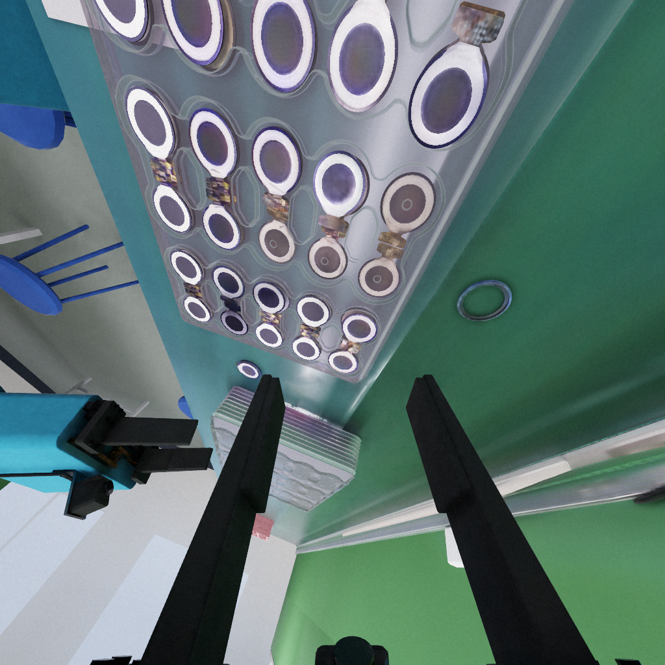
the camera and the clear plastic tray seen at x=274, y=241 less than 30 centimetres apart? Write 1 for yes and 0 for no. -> 1
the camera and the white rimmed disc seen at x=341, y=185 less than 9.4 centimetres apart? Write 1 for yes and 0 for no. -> 0
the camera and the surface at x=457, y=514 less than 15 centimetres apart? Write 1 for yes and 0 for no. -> 1
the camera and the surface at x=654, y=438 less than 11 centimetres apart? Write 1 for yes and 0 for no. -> 0
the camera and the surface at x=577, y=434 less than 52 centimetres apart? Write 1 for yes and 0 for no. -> 1
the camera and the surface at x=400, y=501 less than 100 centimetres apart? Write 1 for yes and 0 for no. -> 1
